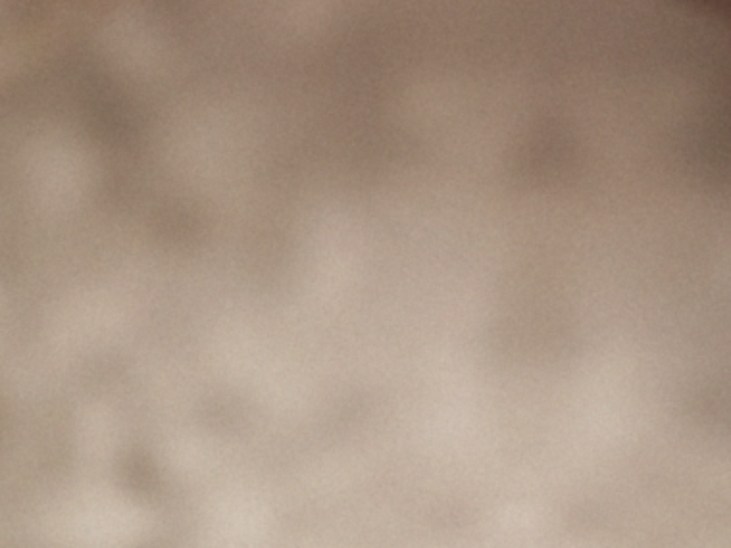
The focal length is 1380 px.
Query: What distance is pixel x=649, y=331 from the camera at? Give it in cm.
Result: 7.8
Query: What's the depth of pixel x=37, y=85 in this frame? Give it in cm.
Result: 6.8
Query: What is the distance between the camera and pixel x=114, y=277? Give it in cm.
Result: 7.3
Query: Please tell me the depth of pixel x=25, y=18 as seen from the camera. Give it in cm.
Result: 6.7
